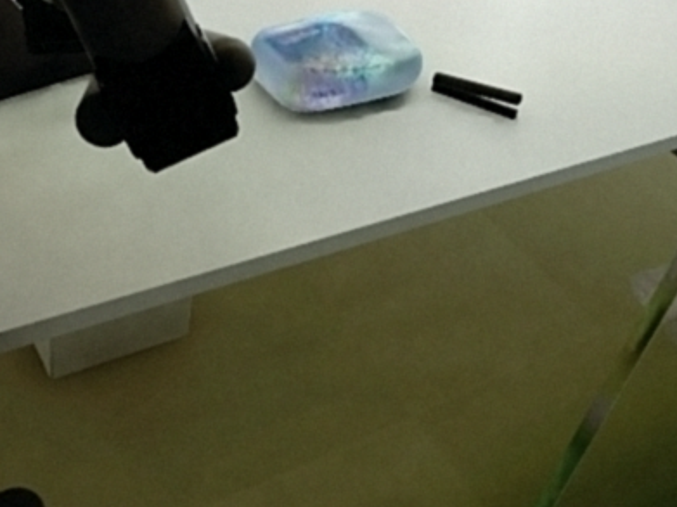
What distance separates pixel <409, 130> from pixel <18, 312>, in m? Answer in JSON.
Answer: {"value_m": 0.488}
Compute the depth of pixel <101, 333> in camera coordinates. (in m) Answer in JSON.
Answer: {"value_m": 1.569}
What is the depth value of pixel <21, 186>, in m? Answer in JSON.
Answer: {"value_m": 0.847}
